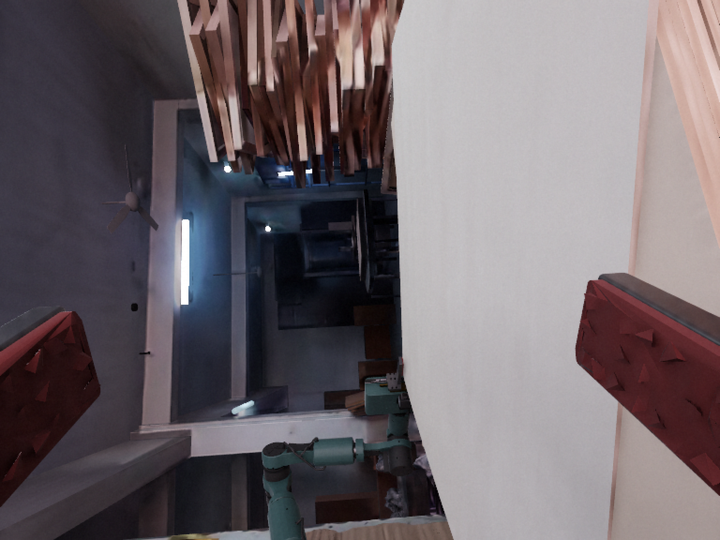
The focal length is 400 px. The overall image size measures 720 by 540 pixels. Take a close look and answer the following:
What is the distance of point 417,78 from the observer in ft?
1.57

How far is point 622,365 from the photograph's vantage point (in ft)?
0.20

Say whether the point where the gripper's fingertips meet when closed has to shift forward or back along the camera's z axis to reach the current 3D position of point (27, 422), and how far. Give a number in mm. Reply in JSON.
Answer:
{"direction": "back", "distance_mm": 17}

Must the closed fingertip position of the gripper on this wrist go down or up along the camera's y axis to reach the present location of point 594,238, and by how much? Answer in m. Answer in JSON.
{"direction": "up", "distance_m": 0.025}

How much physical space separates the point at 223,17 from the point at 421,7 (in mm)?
1553

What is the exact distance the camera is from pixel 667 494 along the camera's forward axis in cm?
13.6

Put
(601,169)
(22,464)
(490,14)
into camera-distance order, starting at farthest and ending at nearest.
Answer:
1. (490,14)
2. (601,169)
3. (22,464)

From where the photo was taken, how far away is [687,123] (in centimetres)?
12.3

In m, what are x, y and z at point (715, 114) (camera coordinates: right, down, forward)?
(0.111, -0.048, 0.125)

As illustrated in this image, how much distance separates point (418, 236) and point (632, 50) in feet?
1.30

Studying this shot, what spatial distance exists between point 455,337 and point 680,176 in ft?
0.88

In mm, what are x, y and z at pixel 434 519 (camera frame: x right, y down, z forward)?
(317, 1063, 1702)

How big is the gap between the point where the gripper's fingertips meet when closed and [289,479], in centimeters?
99.1

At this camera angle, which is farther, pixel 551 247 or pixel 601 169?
pixel 551 247

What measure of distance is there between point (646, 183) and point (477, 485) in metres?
0.28

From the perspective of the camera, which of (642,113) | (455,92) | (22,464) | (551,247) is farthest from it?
(455,92)

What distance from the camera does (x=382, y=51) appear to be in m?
1.61

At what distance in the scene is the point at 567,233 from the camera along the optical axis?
182mm

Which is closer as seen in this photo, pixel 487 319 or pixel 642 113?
pixel 642 113

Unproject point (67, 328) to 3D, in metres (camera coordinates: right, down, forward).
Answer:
(-0.047, 0.009, 0.064)

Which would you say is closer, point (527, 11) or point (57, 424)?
point (57, 424)

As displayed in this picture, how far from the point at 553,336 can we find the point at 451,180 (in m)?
0.20

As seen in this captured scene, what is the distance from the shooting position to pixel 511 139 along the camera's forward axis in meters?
0.23

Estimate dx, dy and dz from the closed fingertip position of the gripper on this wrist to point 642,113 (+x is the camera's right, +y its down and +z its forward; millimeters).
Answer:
(99, -65, 64)

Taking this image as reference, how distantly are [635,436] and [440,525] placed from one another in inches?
56.92

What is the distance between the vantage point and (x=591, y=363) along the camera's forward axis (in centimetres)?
7.0

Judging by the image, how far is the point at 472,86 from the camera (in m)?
0.29
